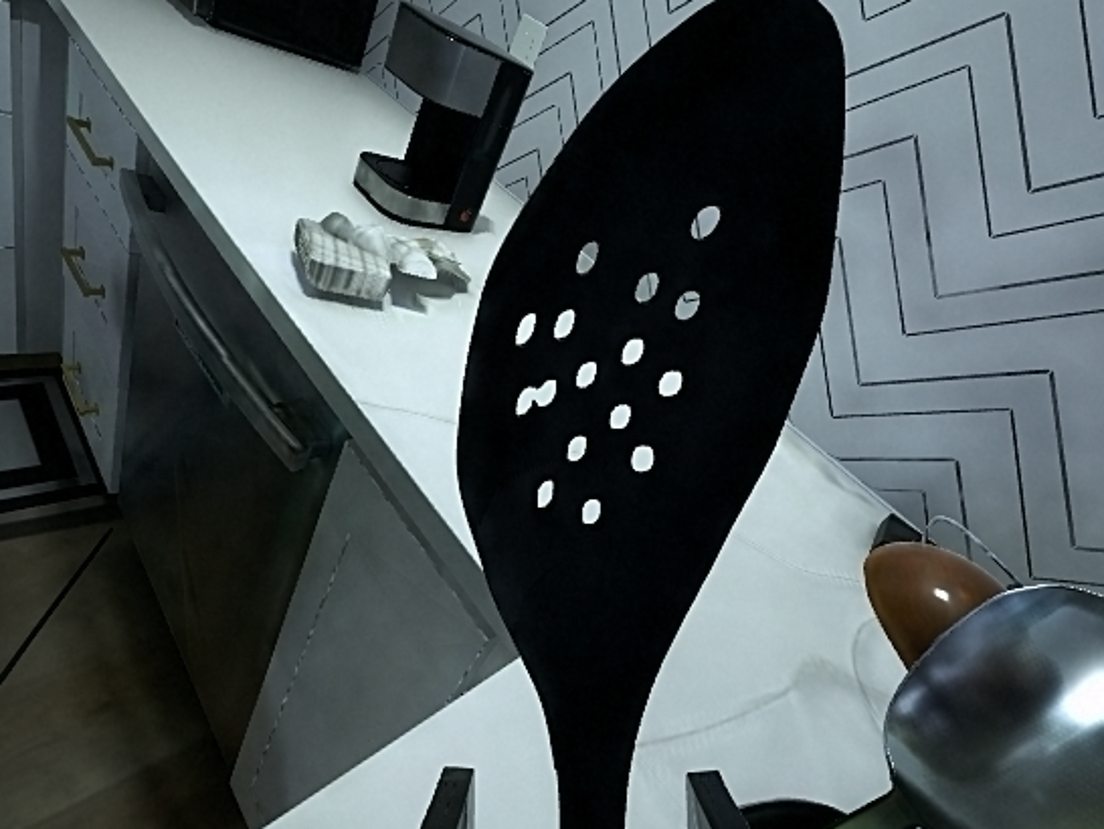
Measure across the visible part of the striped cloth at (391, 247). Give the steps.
Physical span ≈ 16.4 cm
Opposite edges: (327, 229), (464, 268)
Span in pixels = √((464 - 327)² + (268 - 229)²) = 142 px
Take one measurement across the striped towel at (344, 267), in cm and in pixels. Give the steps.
Physical span ≈ 10.6 cm
Opposite edges: (295, 244), (387, 289)
Span in pixels = √((387 - 295)² + (289 - 244)²) = 102 px
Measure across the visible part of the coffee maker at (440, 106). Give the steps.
Physical span ≈ 26.4 cm
Opposite edges: (396, 220), (470, 30)
Span in pixels = √((470 - 396)² + (220 - 30)²) = 204 px
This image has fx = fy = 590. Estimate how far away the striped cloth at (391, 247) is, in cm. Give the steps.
Depth = focal length · physical span / span in pixels = 590 · 16.4 / 142 = 68.1 cm
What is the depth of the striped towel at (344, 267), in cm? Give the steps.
Depth = focal length · physical span / span in pixels = 590 · 10.6 / 102 = 61.3 cm
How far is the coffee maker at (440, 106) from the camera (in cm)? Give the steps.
Depth = focal length · physical span / span in pixels = 590 · 26.4 / 204 = 76.4 cm
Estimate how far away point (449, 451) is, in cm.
50.4
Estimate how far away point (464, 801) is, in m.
0.120
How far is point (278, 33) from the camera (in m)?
1.258
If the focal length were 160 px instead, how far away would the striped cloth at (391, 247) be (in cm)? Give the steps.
Depth = focal length · physical span / span in pixels = 160 · 16.4 / 142 = 18.5 cm
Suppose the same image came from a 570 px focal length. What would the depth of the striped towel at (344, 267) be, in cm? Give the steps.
Depth = focal length · physical span / span in pixels = 570 · 10.6 / 102 = 59.2 cm
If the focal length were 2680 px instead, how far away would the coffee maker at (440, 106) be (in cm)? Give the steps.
Depth = focal length · physical span / span in pixels = 2680 · 26.4 / 204 = 346.8 cm
